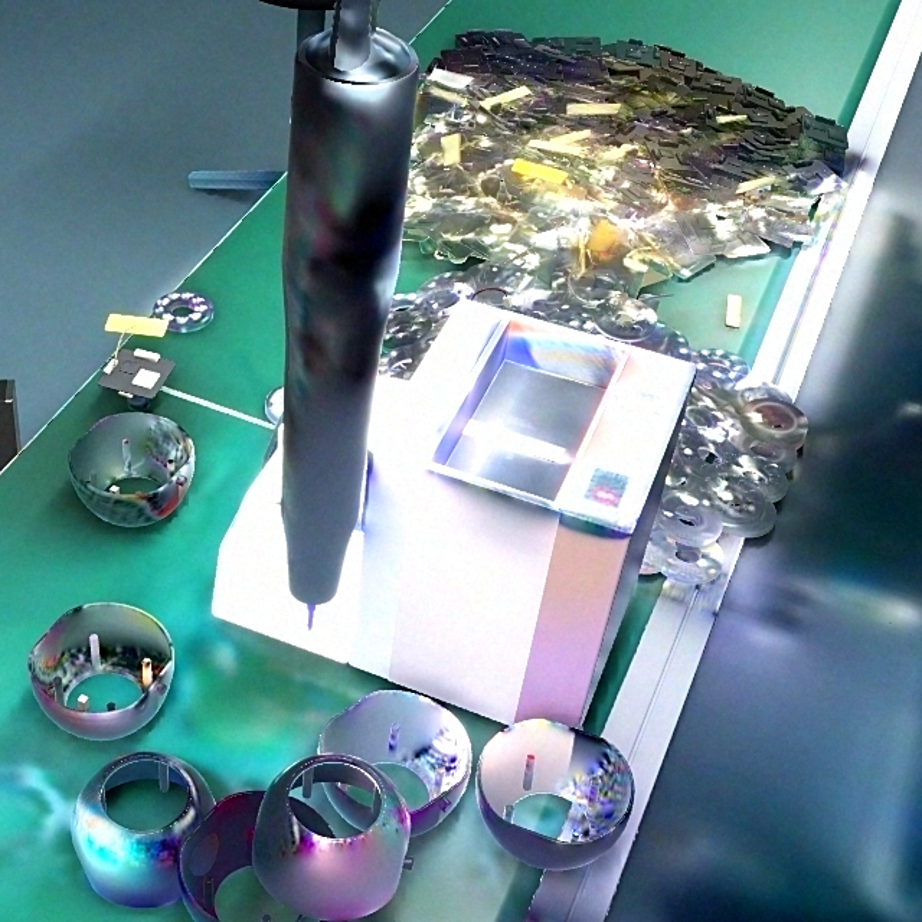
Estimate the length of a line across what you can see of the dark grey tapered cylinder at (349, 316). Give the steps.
Actual span ≈ 4.2 cm
Opposite edges: (283, 310), (387, 320)
Span in pixels = √((387 − 283)² + (320 − 310)²) = 104 px
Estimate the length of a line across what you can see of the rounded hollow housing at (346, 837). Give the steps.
Actual span ≈ 6.6 cm
Opposite edges: (253, 837), (408, 837)
Span in pixels = 408 − 253 = 155 px
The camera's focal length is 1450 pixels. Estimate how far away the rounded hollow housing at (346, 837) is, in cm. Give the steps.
Depth = focal length × actual span / span in pixels = 1450 × 6.6 / 155 = 61.7 cm
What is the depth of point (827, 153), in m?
1.15
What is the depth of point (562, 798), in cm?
70.9
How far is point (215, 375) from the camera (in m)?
0.94
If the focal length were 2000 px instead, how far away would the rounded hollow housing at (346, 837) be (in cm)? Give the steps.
Depth = focal length × actual span / span in pixels = 2000 × 6.6 / 155 = 85.2 cm
